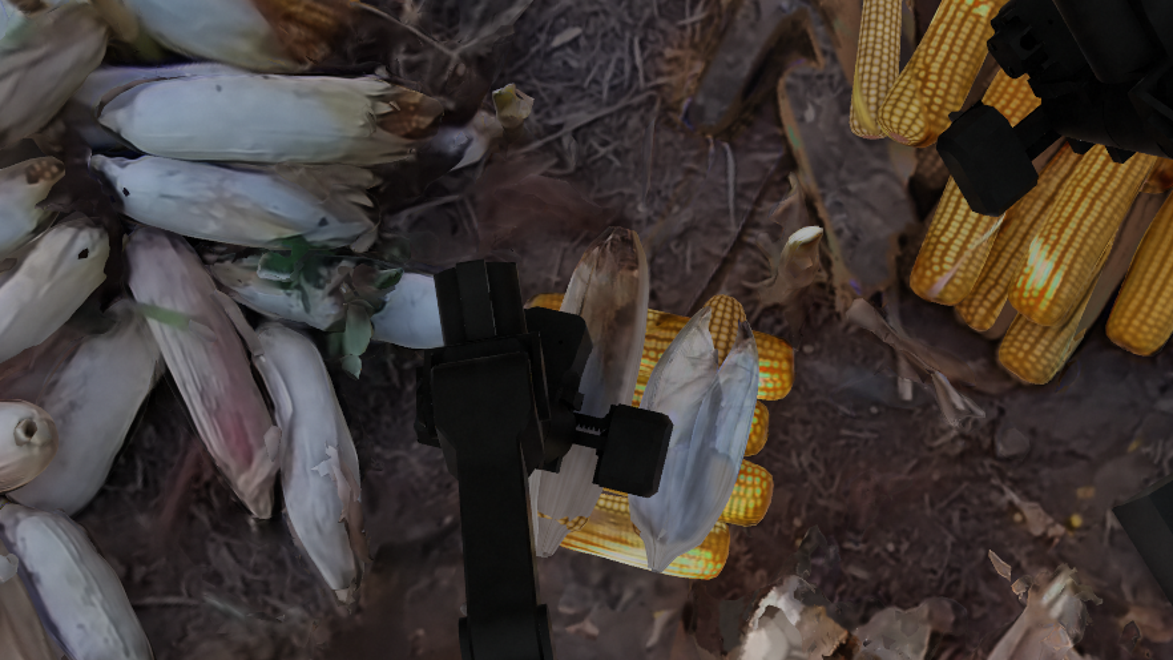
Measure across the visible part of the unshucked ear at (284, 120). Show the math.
True size ≈ 26.6 cm
Opposite edges: (97, 120), (441, 120)
Apparent size = 441 - 97 = 344 px
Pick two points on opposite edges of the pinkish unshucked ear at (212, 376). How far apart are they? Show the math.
True size ≈ 24.9 cm
Opposite edges: (141, 228), (278, 513)
Apparent size = sqrt((278 - 141)^2 + (513 - 228)^2) = 316 px
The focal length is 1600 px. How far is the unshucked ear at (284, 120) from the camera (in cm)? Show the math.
Depth = focal length * true size / apparent size = 1600 * 26.6 / 344 = 123.7 cm
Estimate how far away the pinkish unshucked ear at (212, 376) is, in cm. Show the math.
Depth = focal length * true size / apparent size = 1600 * 24.9 / 316 = 126.1 cm
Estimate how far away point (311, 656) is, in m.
1.308
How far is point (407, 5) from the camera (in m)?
1.324
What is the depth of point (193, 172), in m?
1.255
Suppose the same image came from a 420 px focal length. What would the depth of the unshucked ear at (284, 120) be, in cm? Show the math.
Depth = focal length * true size / apparent size = 420 * 26.6 / 344 = 32.5 cm
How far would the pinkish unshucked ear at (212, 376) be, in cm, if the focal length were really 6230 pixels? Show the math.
Depth = focal length * true size / apparent size = 6230 * 24.9 / 316 = 490.9 cm
